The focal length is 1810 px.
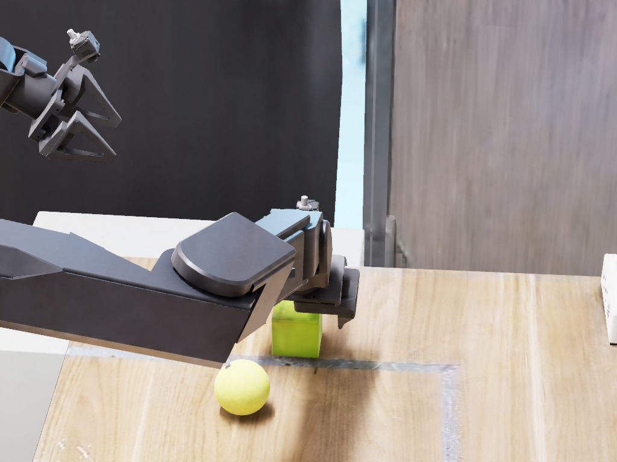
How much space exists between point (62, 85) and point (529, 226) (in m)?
1.64

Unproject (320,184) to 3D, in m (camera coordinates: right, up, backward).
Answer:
(0.023, 0.092, -3.615)

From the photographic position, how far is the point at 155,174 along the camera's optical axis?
3655 mm

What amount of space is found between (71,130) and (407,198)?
1.57 meters

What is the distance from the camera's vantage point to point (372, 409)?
6.903 ft

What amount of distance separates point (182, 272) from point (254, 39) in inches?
70.77

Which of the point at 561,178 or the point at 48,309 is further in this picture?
the point at 561,178

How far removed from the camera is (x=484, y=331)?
2.24m

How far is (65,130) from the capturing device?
7.106 ft

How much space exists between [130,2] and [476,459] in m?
1.66

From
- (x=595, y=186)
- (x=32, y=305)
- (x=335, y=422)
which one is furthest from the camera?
(x=595, y=186)

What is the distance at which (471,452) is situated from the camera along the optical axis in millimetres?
2038

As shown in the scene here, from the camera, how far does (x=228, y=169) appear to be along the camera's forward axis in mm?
3629

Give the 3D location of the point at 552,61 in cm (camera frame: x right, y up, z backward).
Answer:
(46.6, 32.5, -344.8)

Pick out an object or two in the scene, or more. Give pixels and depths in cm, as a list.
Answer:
- yellow-green ball [250,393]: 205.8 cm

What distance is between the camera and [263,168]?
360.9 centimetres

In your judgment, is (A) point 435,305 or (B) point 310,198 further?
(B) point 310,198

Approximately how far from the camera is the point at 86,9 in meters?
3.48
